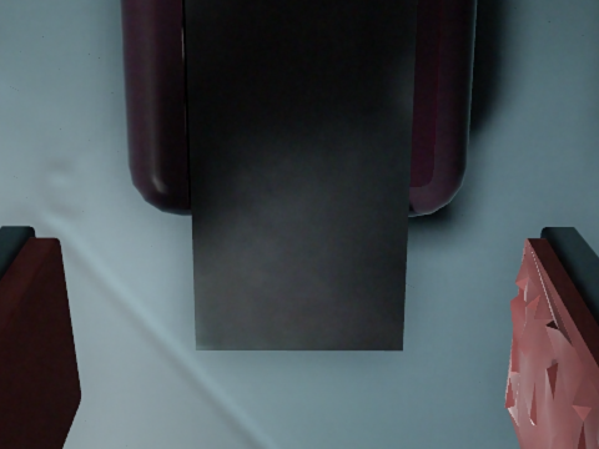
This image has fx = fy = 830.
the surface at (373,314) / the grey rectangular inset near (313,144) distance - 0.025 meters
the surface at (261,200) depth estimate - 0.109 meters
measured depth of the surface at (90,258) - 0.131 meters
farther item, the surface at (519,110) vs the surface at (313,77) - the surface at (519,110)
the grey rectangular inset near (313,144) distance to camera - 0.107 meters
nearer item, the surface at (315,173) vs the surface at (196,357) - the surface at (315,173)
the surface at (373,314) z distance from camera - 0.114 meters
